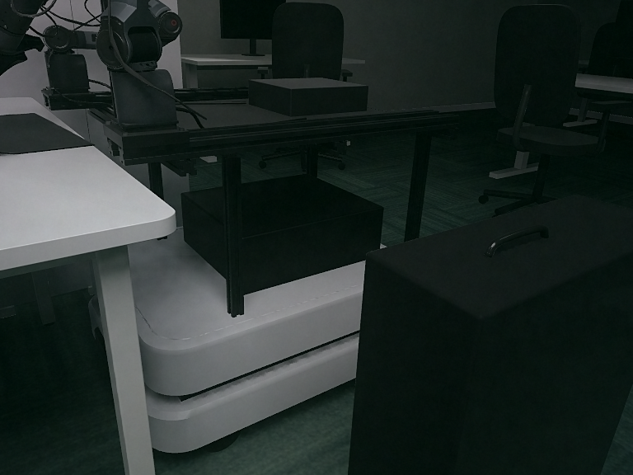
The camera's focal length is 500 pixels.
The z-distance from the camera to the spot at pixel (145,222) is 2.0 ft.
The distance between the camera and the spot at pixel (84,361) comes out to 5.0 ft.
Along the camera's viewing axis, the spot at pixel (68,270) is 6.0 ft out.
